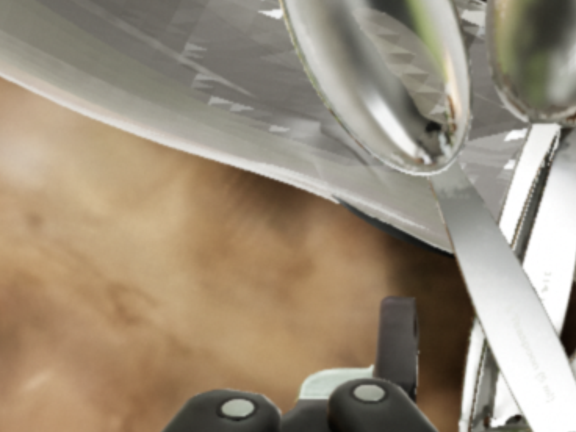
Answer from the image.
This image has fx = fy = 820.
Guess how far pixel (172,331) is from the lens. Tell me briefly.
Maybe 0.188m.

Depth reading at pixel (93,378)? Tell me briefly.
The depth is 0.188m.

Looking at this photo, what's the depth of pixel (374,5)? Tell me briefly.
0.136m, roughly.

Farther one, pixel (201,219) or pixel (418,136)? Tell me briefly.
Pixel (201,219) is more distant.

